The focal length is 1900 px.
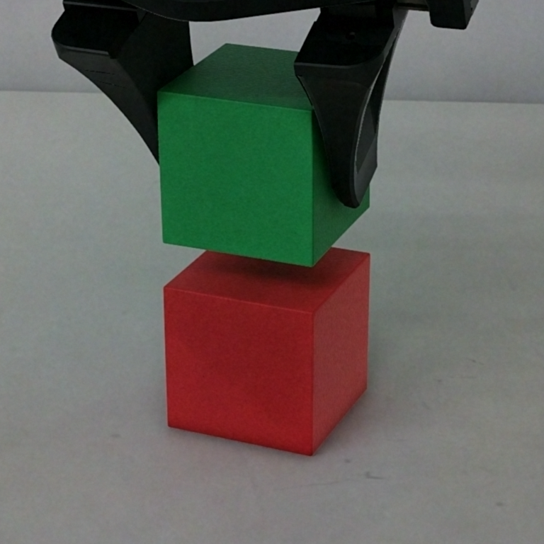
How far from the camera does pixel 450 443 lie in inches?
23.62

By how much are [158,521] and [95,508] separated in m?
0.021

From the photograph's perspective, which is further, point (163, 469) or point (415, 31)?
point (415, 31)

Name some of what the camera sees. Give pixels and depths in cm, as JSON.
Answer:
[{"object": "red cube", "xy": [275, 359], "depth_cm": 58.3}]

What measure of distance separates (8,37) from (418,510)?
430 mm

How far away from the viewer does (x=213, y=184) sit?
56.9 cm

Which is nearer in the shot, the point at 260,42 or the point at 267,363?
the point at 267,363

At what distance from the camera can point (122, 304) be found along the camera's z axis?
27.39 inches

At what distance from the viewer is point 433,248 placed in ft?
2.437

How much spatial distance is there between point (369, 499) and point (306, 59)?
0.137 meters

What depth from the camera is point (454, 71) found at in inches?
35.44

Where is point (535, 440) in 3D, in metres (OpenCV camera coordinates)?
(0.083, 0.053, 0.602)

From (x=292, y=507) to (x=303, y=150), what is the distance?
4.17 inches

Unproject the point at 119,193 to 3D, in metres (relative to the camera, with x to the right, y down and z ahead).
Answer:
(-0.064, -0.033, 0.797)

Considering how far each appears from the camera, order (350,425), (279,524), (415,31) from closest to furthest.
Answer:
(279,524) < (350,425) < (415,31)

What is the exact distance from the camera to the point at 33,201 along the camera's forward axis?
789 mm

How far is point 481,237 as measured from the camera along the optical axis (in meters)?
0.752

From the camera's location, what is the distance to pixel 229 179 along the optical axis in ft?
1.858
